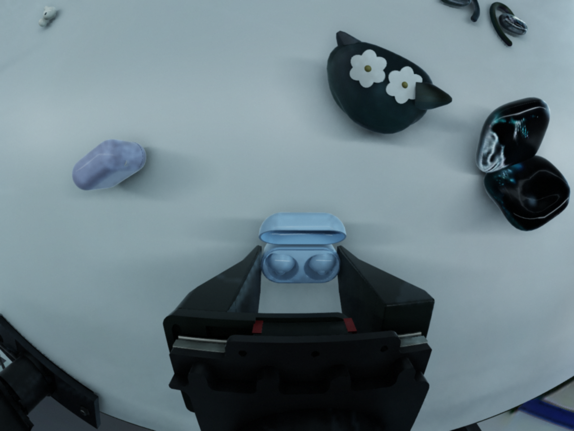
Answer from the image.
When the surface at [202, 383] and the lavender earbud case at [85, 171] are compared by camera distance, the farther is the lavender earbud case at [85, 171].
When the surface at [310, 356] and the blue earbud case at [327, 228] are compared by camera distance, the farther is the blue earbud case at [327, 228].
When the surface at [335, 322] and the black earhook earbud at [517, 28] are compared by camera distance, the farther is the black earhook earbud at [517, 28].
